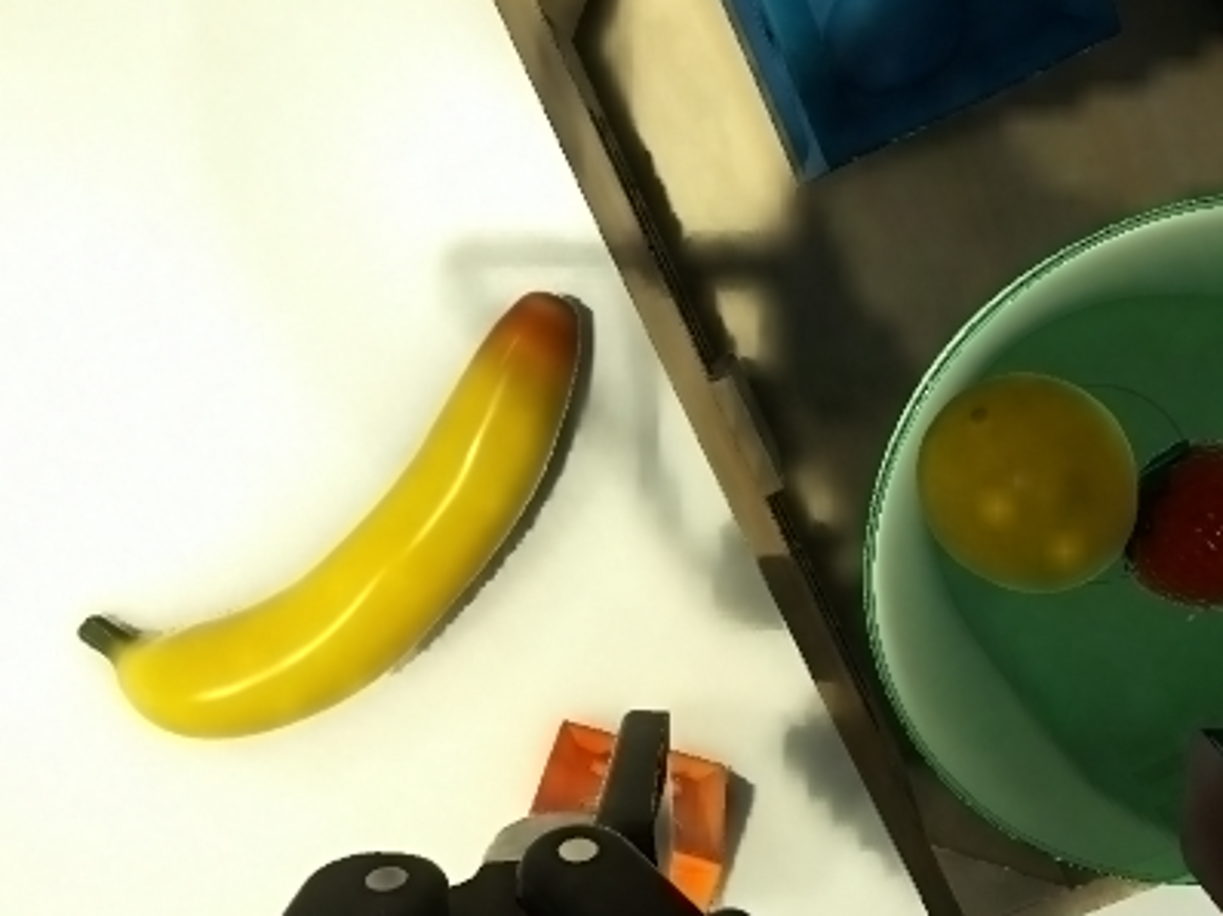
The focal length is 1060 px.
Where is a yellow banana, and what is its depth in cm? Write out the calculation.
Pixel: (502, 450)
Endpoints: (141, 716), (567, 400)
Span in the image = sqrt((567 - 141)^2 + (716 - 400)^2) = 530 px
Actual span ≈ 14.9 cm
Distance = focal length * actual span / span in the image = 1060 * 14.9 / 530 = 29.8 cm
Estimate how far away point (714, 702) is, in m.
0.33
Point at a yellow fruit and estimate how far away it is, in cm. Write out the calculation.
Pixel: (1024, 471)
Endpoints: (915, 482), (1136, 482)
Span in the image = 1136 - 915 = 221 px
Actual span ≈ 5.3 cm
Distance = focal length * actual span / span in the image = 1060 * 5.3 / 221 = 25.4 cm
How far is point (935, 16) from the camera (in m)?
0.18
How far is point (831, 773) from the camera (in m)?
0.33
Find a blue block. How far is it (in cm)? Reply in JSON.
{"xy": [914, 4], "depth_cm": 17.7}
